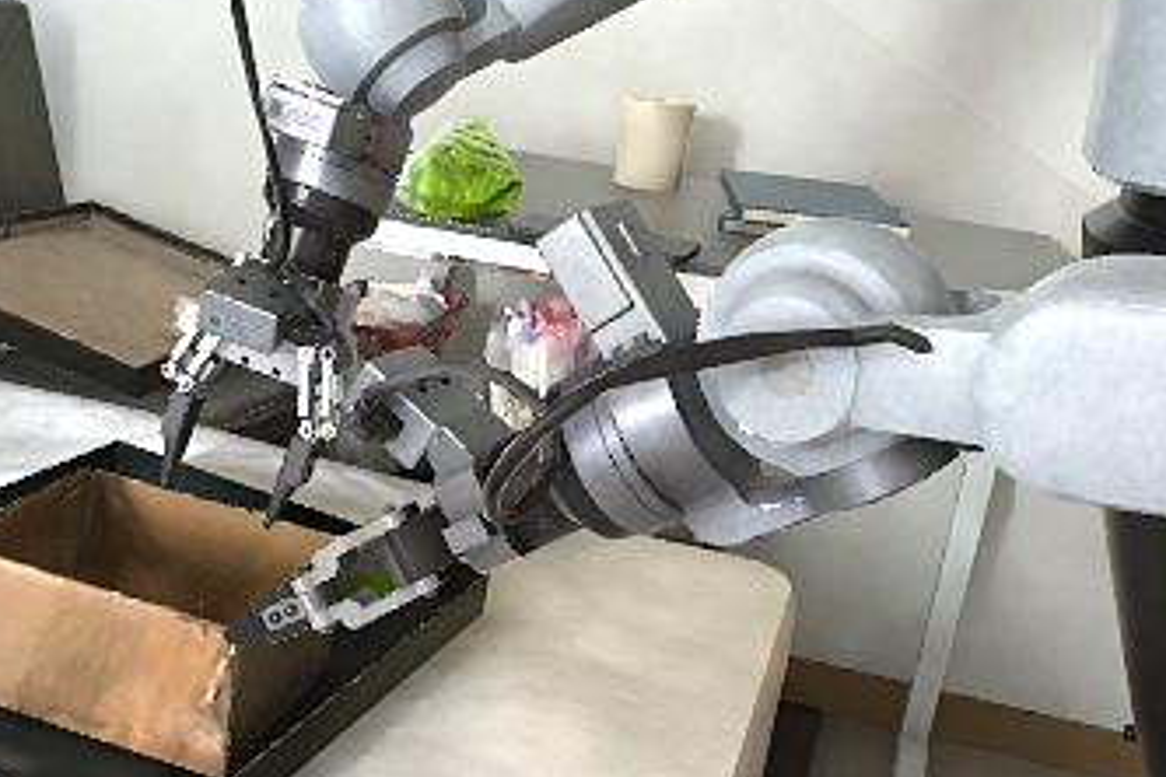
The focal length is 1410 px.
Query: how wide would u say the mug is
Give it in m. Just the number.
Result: 0.08
